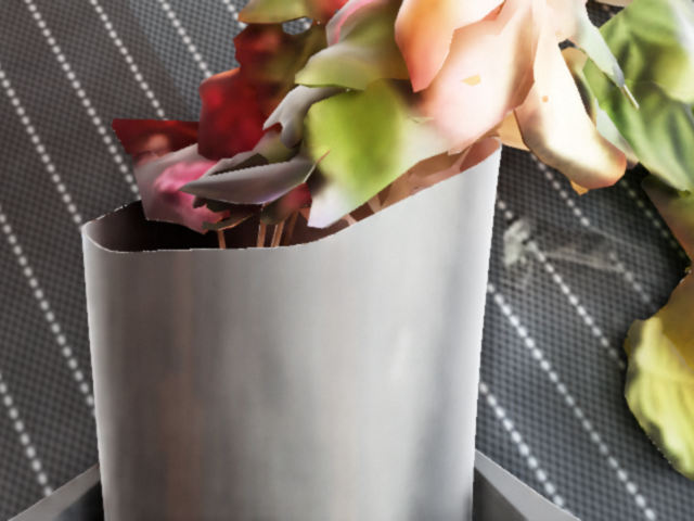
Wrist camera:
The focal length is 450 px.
**Checking: how far is pixel (312, 359) from my camera right now? [centimeters] Digits only.**
6.5

**Camera distance of pixel (248, 407)? [centimeters] Digits only.**
6.4

**What's the length of the vector from pixel (312, 359) to pixel (321, 256)? [centimeters] Digits only.**
1.5

**How far is it from pixel (124, 330) over to pixel (376, 151)? [centimeters] Digits only.**
4.8

